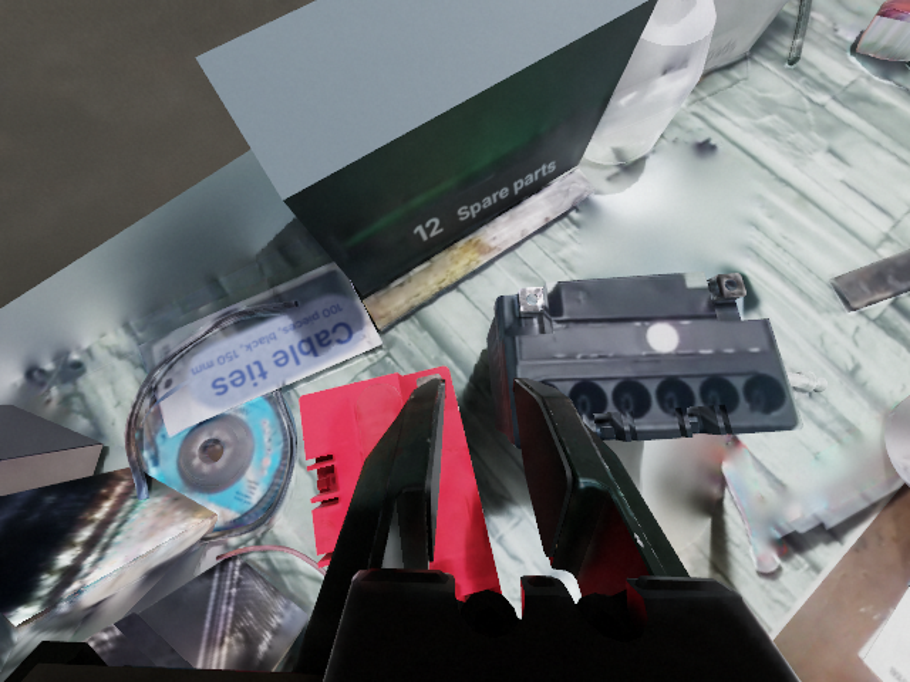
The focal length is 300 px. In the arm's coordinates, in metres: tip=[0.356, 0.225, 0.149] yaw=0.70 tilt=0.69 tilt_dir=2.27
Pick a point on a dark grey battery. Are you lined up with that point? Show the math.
Dark grey battery: at (606, 338)
Spot straight below the gripper: (471, 396)
Error right in the picture ≈ 0.053 m
Error up in the picture ≈ 0.021 m
Picture right, in the arm's axes = (cos(yaw), sin(yaw)) = (cos(0.70), sin(0.70)) = (0.765, 0.644)
Picture up, in the arm's axes = (-sin(yaw), cos(yaw)) = (-0.644, 0.765)
Move = error right · picture right + error up · picture up = 0.053 · (0.765, 0.644) + 0.021 · (-0.644, 0.765) = (0.027, 0.050) m
Goal = tip + move = (0.356, 0.225) + (0.027, 0.050) = (0.383, 0.275) m
Length of the move = √(0.027² + 0.050²) = 0.057 m
Lined up (within 0.02 m)? 0.057 ≥ 0.02, so no
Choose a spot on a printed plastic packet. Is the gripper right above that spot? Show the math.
Printed plastic packet: at (275, 363)
Spot straight below the gripper: (471, 396)
Error right in the picture ≈ -0.145 m
Error up in the picture ≈ 0.022 m
Picture right, in the arm's axes = (cos(yaw), sin(yaw)) = (cos(0.70), sin(0.70)) = (0.765, 0.644)
Picture up, in the arm's axes = (-sin(yaw), cos(yaw)) = (-0.644, 0.765)
Move = error right · picture right + error up · picture up = -0.145 · (0.765, 0.644) + 0.022 · (-0.644, 0.765) = (-0.125, -0.077) m
Goal = tip + move = (0.356, 0.225) + (-0.125, -0.077) = (0.231, 0.148) m
Length of the move = √((-0.125)² + (-0.077)²) = 0.147 m
Lined up (within 0.02 m)? 0.147 ≥ 0.02, so no
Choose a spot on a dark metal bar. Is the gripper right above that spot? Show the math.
Dark metal bar: at (896, 282)
Spot straight below the gripper: (471, 396)
Error right in the picture ≈ 0.322 m
Error up in the picture ≈ 0.091 m
Picture right, in the arm's axes = (cos(yaw), sin(yaw)) = (cos(0.70), sin(0.70)) = (0.765, 0.644)
Picture up, in the arm's axes = (-sin(yaw), cos(yaw)) = (-0.644, 0.765)
Move = error right · picture right + error up · picture up = 0.322 · (0.765, 0.644) + 0.091 · (-0.644, 0.765) = (0.188, 0.277) m
Goal = tip + move = (0.356, 0.225) + (0.188, 0.277) = (0.544, 0.502) m
Length of the move = √(0.188² + 0.277²) = 0.335 m
Lined up (within 0.02 m)? 0.335 ≥ 0.02, so no
